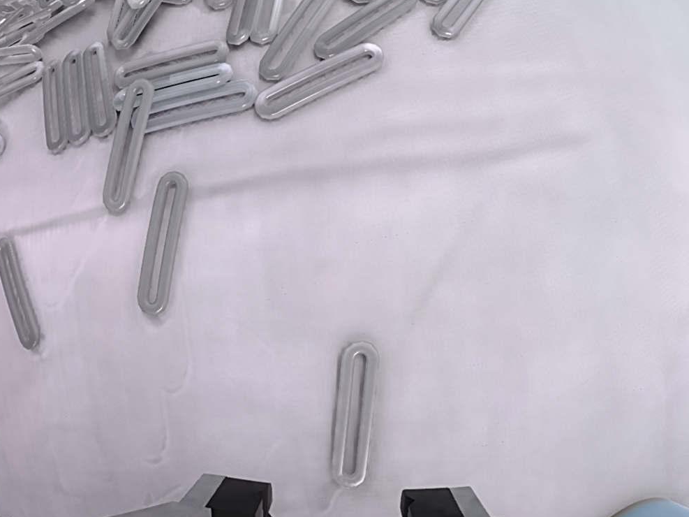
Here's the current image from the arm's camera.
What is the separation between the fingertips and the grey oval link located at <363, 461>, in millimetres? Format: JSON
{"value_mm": 70}

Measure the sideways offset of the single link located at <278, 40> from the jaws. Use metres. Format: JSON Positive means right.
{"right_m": -0.029}

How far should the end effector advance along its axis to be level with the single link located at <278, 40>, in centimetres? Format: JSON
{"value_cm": 7.1}

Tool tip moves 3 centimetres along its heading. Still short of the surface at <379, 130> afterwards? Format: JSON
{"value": true}

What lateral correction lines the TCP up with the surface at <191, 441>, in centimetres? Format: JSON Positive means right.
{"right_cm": -6.3}

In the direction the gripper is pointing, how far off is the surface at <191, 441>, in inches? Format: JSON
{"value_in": 2.9}

